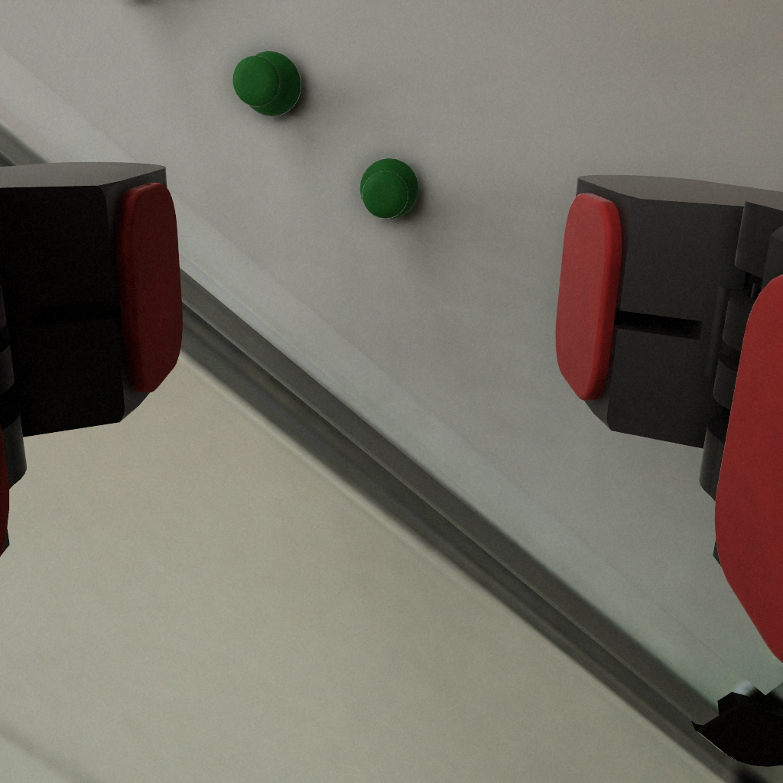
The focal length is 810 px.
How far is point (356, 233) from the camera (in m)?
0.22
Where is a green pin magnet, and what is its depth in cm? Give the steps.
Pixel: (380, 190)
Opposite edges: (360, 188), (418, 188)
Apparent span = 418 − 360 = 58 px
Physical span ≈ 1.5 cm
Depth = focal length × physical span ÷ apparent span = 810 × 1.5 ÷ 58 = 20.9 cm
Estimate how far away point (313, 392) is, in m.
0.23
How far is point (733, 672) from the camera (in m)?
0.26
